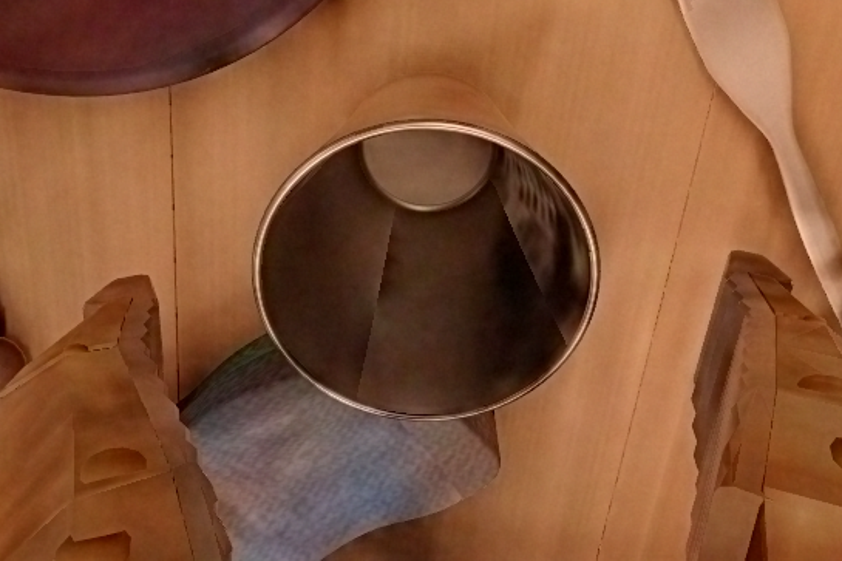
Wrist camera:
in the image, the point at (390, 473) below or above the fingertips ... below
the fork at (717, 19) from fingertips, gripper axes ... 8 cm right / 4 cm up / 8 cm forward
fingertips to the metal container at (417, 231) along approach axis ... 7 cm
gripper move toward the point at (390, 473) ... 1 cm left / 9 cm down / 5 cm forward
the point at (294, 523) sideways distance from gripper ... 4 cm left
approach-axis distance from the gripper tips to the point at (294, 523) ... 5 cm
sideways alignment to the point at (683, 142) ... 7 cm right
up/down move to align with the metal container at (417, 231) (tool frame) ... 2 cm down
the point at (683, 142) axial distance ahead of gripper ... 8 cm
